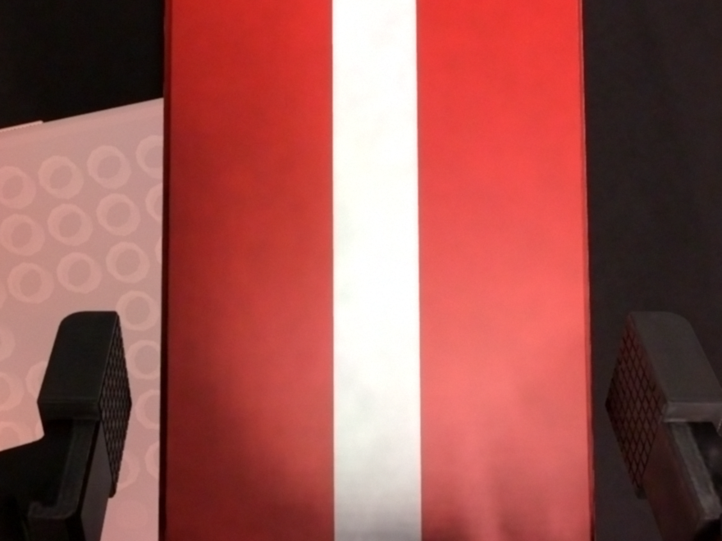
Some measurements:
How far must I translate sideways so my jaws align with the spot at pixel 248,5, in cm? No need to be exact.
Roughly 2cm to the left for the spot at pixel 248,5.
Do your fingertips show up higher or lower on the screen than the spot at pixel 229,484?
In the image, the fingertips appear higher than the spot at pixel 229,484.
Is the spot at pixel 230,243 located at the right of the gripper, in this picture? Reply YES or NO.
NO
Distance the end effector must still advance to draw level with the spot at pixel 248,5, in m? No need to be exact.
Looks like 0.03m.
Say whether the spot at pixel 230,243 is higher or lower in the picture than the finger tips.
In the picture, the spot at pixel 230,243 appears higher than the finger tips.
